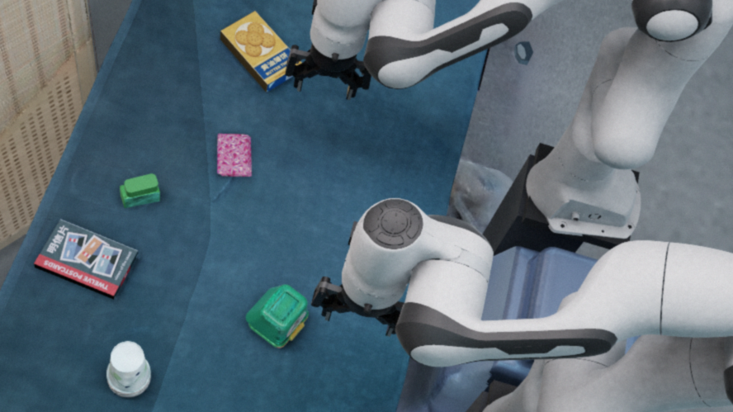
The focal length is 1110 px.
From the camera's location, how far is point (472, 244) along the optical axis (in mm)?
1373

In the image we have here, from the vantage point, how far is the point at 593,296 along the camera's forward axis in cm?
129.5

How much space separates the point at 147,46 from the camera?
2153mm

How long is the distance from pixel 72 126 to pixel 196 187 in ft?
1.847

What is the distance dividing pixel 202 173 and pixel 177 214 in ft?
0.311

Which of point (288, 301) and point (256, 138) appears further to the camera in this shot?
point (256, 138)

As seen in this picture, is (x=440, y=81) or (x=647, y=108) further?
(x=440, y=81)

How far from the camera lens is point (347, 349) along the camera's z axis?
194.1 cm

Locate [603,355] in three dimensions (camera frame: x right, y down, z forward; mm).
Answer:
(333, 210, 1569)

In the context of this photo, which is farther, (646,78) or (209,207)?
(209,207)

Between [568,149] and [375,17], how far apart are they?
49.2 centimetres

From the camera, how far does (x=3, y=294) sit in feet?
6.175

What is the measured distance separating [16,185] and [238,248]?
29.49 inches

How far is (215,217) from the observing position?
2014 millimetres

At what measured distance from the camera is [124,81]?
2110 millimetres

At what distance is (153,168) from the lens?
2.038 meters

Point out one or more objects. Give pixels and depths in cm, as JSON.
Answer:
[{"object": "green block", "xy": [143, 188], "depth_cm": 195.5}, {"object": "pink patterned rectangle", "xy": [232, 149], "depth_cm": 207.5}, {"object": "green container", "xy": [277, 306], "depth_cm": 187.8}]

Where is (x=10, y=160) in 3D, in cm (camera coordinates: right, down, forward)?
(-76.6, -9.8, 238.5)
